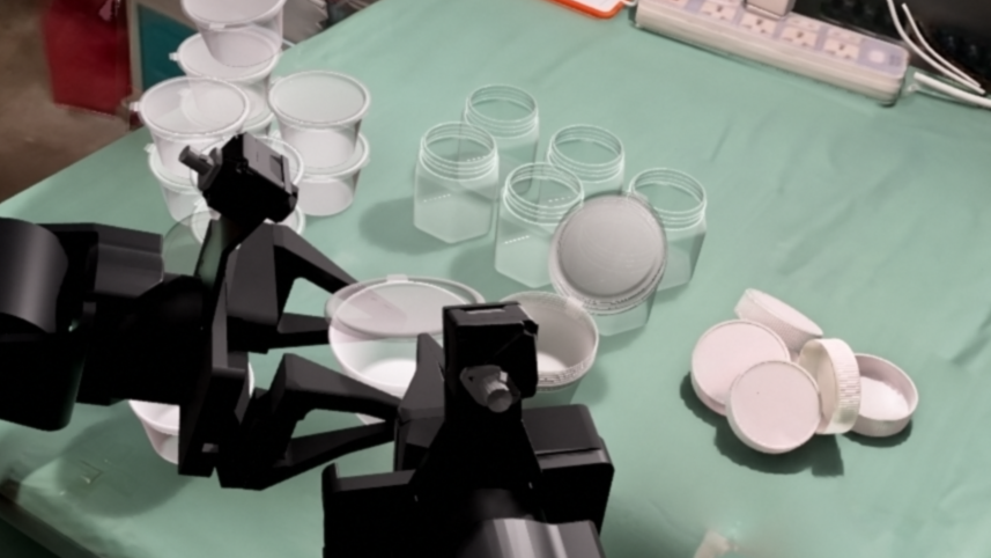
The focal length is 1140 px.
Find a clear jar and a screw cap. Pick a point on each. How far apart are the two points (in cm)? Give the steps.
Clear jar: at (446, 148), depth ≈ 83.3 cm
Screw cap: at (762, 401), depth ≈ 69.1 cm
Difference across the image ≈ 26.0 cm
Depth difference = 83.3 − 69.1 = 14.2 cm
Distance = √(difference across the image² + depth difference²) = √(26.0² + 14.2²) = 29.6 cm
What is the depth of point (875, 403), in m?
0.736
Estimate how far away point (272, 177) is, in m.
0.439
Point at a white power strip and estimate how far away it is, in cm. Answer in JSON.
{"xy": [789, 45], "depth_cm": 103.1}
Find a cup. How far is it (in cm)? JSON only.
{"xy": [253, 29], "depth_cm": 78.0}
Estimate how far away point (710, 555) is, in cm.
63.7
